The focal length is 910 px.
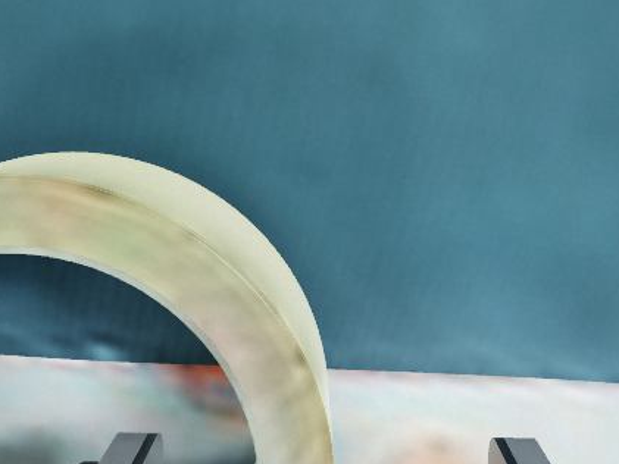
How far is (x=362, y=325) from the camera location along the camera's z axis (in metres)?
0.185

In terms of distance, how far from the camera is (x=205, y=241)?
0.453 ft

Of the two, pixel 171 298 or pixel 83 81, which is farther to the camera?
pixel 83 81

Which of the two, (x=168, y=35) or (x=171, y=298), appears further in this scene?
(x=168, y=35)

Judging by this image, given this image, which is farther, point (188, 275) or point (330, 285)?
point (330, 285)

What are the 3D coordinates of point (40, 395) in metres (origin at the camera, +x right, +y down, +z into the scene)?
(-0.055, 0.034, 0.187)

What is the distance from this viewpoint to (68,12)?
174 mm

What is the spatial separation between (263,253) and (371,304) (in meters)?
0.030

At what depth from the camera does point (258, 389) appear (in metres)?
0.142

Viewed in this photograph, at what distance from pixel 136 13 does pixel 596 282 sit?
0.106 m

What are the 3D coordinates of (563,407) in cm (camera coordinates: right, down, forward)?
(5.2, 3.6, 18.8)

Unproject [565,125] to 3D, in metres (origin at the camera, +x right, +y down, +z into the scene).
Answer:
(0.050, -0.021, 0.179)

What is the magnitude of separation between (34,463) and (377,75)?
0.349 ft

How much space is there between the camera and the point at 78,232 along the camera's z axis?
5.41 inches

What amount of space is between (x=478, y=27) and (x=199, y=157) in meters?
0.060

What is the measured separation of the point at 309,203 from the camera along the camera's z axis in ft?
0.594

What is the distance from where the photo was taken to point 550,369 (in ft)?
0.614

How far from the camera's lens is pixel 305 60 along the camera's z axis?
176 millimetres

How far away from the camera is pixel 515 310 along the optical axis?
185 millimetres

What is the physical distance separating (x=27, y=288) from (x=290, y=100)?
6.5 centimetres
